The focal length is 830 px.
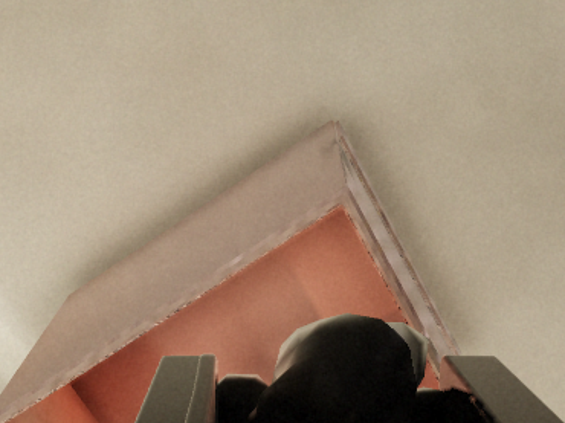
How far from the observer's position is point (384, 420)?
0.09 meters

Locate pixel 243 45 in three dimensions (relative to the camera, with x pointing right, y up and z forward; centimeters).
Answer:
(-0.9, 3.8, 19.6)

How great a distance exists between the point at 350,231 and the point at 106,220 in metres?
0.07

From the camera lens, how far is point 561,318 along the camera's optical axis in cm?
21.6

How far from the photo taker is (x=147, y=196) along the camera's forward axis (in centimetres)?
20.5

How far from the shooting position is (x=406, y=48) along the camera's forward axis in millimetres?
196

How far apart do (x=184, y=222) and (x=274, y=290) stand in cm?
3.4

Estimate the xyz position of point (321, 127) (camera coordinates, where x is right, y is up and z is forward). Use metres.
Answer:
(0.009, 0.019, 0.196)

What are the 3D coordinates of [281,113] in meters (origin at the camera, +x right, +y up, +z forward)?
(0.000, 0.023, 0.200)

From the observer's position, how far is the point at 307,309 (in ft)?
0.58

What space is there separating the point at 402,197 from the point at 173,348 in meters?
0.07

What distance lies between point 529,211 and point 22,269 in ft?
0.42

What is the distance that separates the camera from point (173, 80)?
0.648 feet

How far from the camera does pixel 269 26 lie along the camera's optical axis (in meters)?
0.19

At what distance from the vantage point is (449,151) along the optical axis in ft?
0.67

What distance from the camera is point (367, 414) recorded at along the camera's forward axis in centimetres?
8.3
